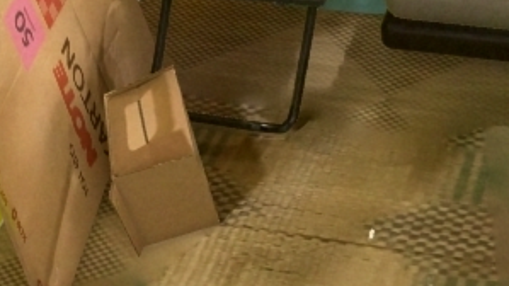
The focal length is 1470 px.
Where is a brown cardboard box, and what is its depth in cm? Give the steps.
Position in the image: (157, 206)
Edge pixels: (127, 85), (173, 238)
Size in pixels = √((173 - 127)² + (238 - 85)²) = 160 px
Real size ≈ 29.1 cm
Distance from the camera = focal length × real size / size in pixels = 1470 × 29.1 / 160 = 267.4 cm
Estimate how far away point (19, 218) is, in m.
2.348
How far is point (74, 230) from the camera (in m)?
2.531
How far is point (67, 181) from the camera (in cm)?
253.1
